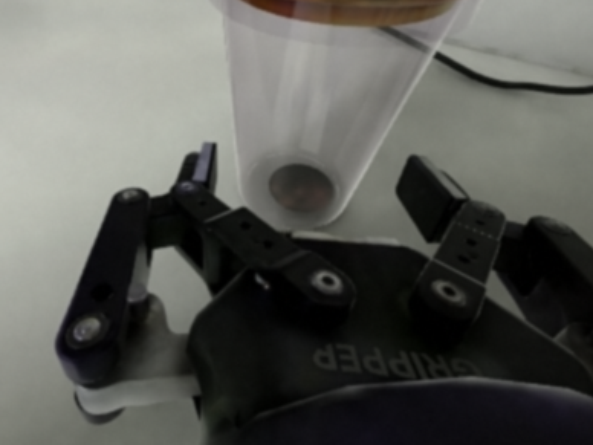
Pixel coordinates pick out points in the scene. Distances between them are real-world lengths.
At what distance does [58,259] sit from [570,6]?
0.467m

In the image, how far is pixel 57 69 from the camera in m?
0.261

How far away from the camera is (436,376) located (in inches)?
2.94

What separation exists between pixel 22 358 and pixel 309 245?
14.5 cm

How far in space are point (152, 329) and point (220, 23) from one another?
1.290 feet

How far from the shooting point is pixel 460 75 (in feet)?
1.116

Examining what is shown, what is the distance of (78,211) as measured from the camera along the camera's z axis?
0.596 feet

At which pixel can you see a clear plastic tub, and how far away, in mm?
(294,159), 147 mm

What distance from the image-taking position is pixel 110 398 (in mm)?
66

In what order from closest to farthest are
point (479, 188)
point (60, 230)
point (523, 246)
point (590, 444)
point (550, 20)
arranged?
1. point (590, 444)
2. point (523, 246)
3. point (60, 230)
4. point (479, 188)
5. point (550, 20)

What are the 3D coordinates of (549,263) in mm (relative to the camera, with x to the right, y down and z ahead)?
(71, 10, 117)

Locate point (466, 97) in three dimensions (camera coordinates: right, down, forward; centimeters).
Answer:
(14.6, -11.7, 31.8)

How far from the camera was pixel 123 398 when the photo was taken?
69mm

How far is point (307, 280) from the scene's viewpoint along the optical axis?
75mm

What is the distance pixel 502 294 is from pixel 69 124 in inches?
12.06

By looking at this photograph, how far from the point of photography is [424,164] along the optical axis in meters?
0.151

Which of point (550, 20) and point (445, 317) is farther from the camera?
point (550, 20)

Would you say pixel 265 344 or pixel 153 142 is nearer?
pixel 265 344
